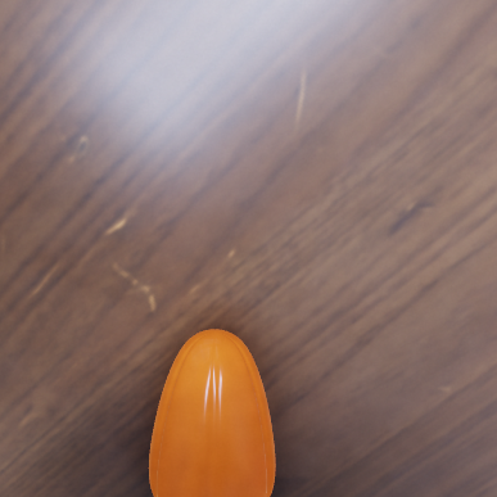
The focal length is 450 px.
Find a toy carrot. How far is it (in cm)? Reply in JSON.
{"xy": [208, 443], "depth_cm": 11.8}
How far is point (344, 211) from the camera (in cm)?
13.4
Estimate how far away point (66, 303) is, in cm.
14.4
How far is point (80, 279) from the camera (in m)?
0.142
